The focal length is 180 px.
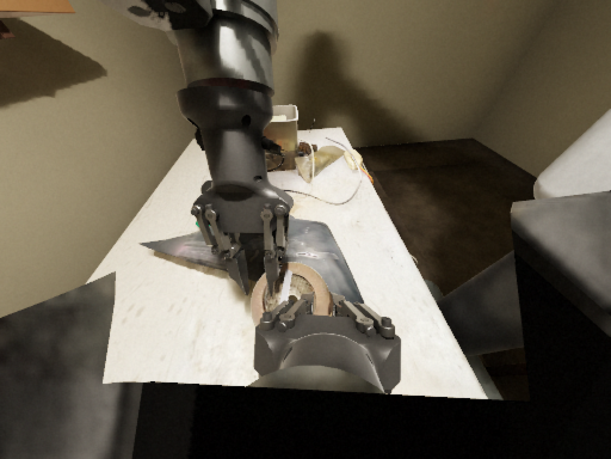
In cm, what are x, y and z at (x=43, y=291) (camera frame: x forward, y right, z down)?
(43.0, -62.5, 14.7)

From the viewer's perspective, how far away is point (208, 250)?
359mm

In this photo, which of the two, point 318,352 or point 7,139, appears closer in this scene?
point 318,352

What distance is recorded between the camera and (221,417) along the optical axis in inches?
0.58

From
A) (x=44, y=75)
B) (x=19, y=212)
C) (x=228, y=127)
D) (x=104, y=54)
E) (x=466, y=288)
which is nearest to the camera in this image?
(x=228, y=127)

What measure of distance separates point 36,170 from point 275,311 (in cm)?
72.8

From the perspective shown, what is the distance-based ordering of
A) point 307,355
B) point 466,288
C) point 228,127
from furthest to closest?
point 466,288, point 228,127, point 307,355

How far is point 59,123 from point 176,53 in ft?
2.994

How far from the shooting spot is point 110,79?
638 mm

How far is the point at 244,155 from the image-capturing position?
139mm

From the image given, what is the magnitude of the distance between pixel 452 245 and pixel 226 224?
1.708m

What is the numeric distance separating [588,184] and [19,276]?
37.66 inches

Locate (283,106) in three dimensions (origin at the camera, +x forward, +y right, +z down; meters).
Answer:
(0.647, -0.079, -0.439)

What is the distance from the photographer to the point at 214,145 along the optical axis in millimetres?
134

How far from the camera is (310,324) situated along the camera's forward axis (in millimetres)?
125

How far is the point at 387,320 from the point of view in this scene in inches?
4.40

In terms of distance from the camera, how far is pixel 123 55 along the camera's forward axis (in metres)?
0.698

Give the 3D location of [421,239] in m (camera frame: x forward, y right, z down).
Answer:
(1.427, 0.921, 0.080)

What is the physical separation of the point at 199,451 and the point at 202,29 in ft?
0.538

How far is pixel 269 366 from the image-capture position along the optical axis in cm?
10.3

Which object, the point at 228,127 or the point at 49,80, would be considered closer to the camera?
the point at 228,127

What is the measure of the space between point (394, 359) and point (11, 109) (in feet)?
2.781

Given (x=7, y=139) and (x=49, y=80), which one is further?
(x=49, y=80)
